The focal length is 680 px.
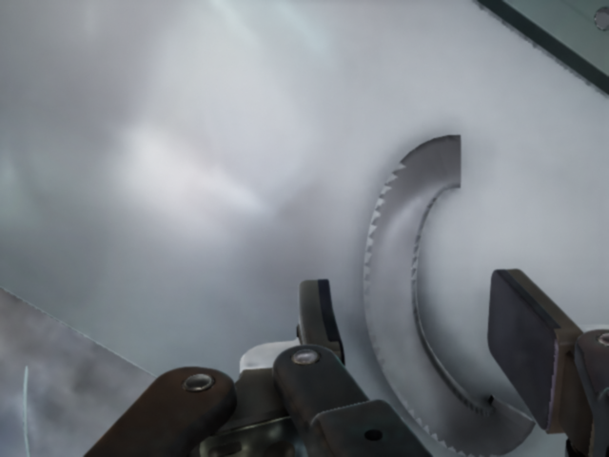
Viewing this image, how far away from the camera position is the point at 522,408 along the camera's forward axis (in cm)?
21.2

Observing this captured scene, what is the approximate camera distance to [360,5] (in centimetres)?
19.8

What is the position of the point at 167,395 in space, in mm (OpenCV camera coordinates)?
(-22, 27, 109)

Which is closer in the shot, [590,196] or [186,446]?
[186,446]

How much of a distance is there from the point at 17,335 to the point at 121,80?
85.1 cm

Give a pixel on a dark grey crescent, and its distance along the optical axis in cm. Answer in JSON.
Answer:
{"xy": [389, 322], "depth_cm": 19.6}

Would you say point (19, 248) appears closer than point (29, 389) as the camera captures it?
Yes

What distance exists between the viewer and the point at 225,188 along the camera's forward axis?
20.0 centimetres

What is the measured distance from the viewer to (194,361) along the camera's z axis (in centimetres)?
20.5

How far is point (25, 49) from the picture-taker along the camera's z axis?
0.193m

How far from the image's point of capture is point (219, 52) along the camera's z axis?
0.645ft

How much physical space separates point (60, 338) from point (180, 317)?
0.818 metres

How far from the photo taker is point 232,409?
111 mm

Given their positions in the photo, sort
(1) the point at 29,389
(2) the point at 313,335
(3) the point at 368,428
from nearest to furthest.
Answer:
(3) the point at 368,428 → (2) the point at 313,335 → (1) the point at 29,389

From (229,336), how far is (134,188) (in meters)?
0.052

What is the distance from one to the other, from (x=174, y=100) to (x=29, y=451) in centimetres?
89.9

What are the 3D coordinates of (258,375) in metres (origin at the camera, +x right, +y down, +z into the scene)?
(-0.008, 0.027, 0.124)

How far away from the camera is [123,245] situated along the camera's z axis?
200 millimetres
